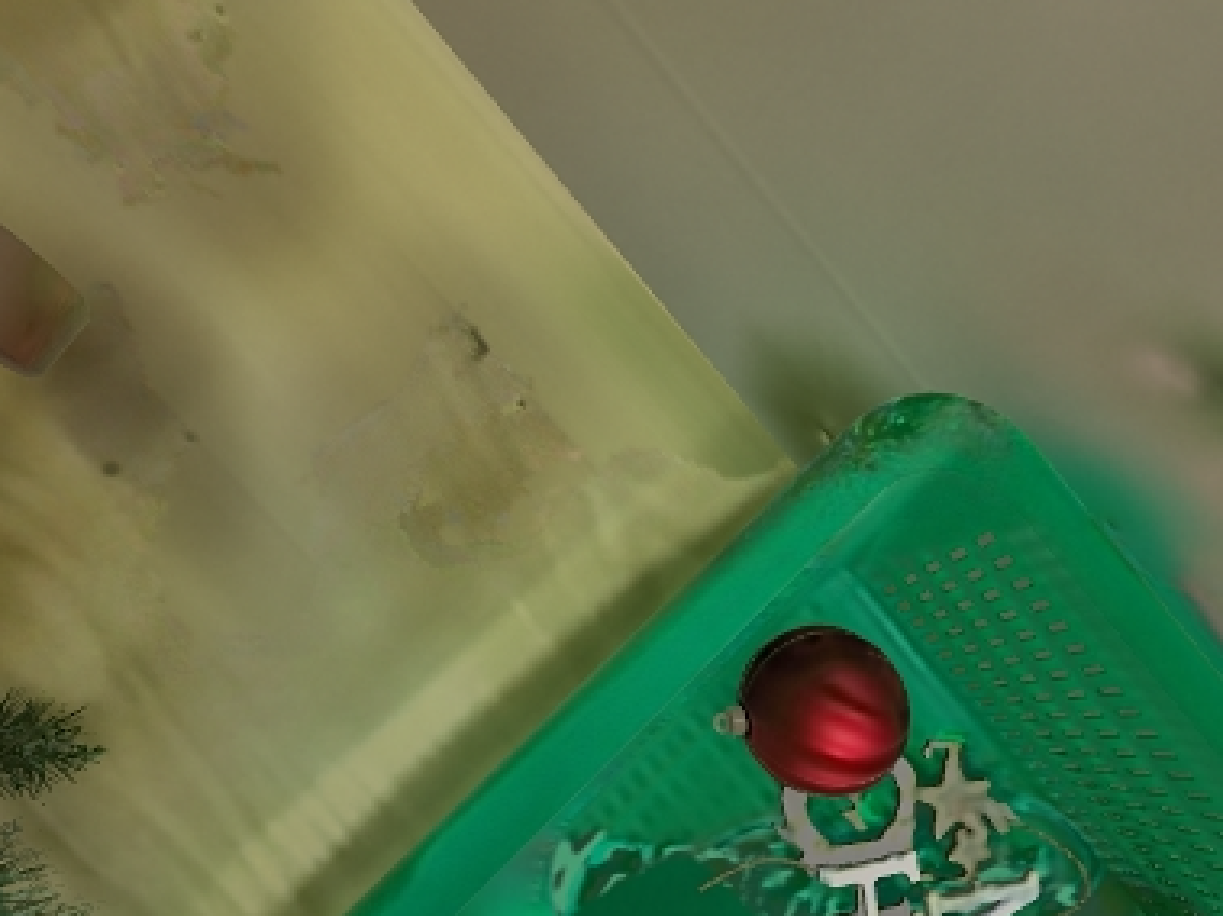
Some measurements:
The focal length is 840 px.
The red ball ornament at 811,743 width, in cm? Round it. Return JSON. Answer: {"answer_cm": 5}
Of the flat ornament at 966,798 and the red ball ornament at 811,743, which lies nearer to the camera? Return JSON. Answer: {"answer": "red ball ornament"}
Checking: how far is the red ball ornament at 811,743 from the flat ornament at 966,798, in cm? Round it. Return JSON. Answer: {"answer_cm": 10}
